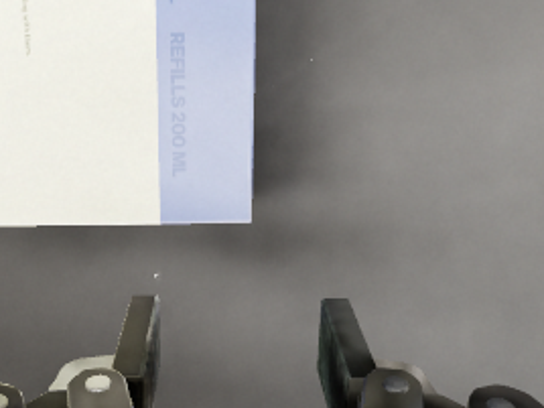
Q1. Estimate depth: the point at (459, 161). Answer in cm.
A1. Approximately 21.9 cm.

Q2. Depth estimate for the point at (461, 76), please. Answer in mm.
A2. The camera is 212 mm from the point at (461, 76).

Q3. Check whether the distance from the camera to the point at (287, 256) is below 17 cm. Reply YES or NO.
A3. NO

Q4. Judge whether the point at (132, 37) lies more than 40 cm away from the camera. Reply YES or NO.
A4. NO

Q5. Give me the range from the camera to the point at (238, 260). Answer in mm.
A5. 222 mm from the camera.

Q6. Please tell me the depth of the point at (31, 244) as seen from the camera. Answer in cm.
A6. That's 21.4 cm.

